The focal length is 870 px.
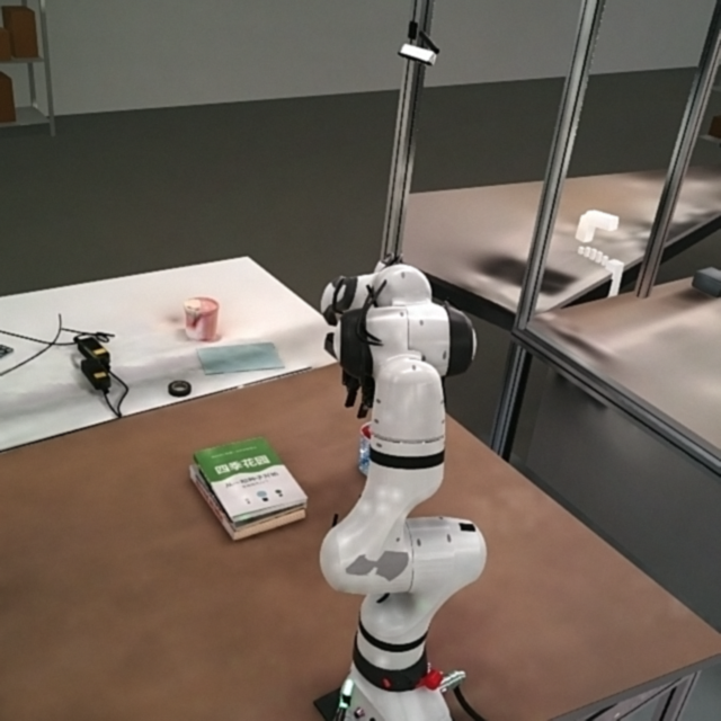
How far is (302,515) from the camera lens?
188.9 centimetres

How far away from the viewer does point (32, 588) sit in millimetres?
1650

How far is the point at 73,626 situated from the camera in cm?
158.1

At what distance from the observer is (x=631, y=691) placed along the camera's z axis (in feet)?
5.223

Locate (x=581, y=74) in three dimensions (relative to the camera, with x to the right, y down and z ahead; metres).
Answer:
(0.615, -0.794, 2.414)

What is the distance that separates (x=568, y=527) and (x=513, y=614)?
319mm

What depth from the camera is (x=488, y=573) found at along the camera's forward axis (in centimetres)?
180.0

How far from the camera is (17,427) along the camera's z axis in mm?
2080

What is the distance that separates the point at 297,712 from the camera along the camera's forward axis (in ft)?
4.825

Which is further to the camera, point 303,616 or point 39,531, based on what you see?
point 39,531

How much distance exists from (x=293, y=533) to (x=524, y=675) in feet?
1.822

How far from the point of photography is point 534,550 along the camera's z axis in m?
1.876

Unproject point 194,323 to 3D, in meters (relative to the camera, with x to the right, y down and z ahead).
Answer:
(-0.474, -0.104, 2.478)

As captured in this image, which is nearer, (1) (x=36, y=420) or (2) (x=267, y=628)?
(2) (x=267, y=628)

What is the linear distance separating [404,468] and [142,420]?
108.5 centimetres

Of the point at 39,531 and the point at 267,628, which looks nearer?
the point at 267,628

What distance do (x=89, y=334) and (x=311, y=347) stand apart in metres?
0.634
